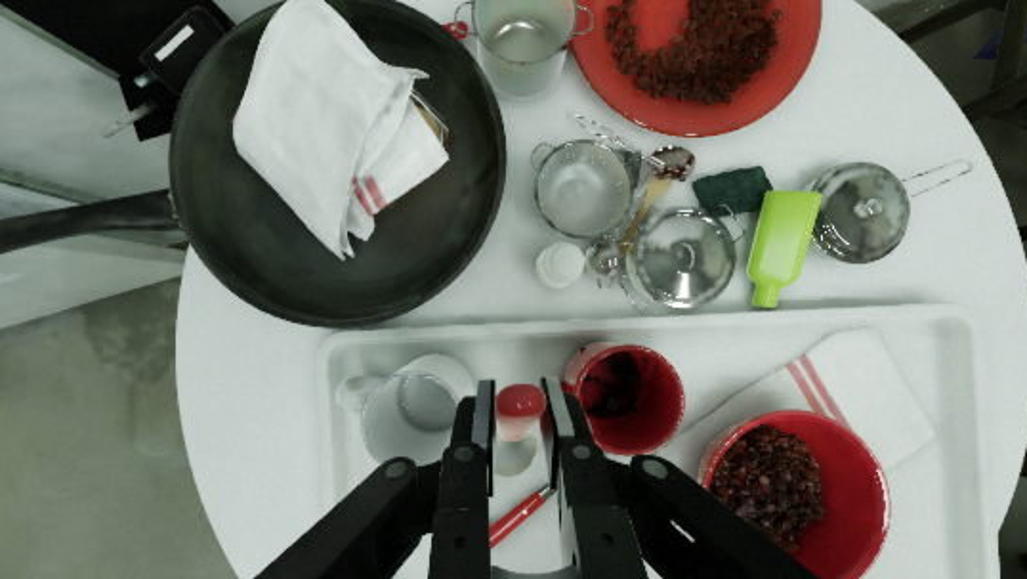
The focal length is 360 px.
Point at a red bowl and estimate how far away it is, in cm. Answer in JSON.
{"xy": [848, 513], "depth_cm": 33.7}
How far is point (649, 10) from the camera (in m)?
0.389
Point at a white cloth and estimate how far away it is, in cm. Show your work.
Position in the image: (356, 132)
Opposite edges: (259, 45), (407, 190)
Size in pixels = sqrt((407 - 259)^2 + (190 - 45)^2) = 207 px
True size ≈ 17.7 cm
Depth = focal length * true size / size in pixels = 360 * 17.7 / 207 = 30.8 cm
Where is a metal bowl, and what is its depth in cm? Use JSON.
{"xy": [592, 188], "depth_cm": 38.1}
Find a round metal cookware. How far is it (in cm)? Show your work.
Position in the image: (863, 209)
Opposite edges: (861, 162), (861, 257)
Size in pixels = 257 - 162 = 95 px
True size ≈ 9.3 cm
Depth = focal length * true size / size in pixels = 360 * 9.3 / 95 = 35.2 cm
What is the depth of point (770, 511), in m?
0.353
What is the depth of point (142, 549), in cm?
110.6
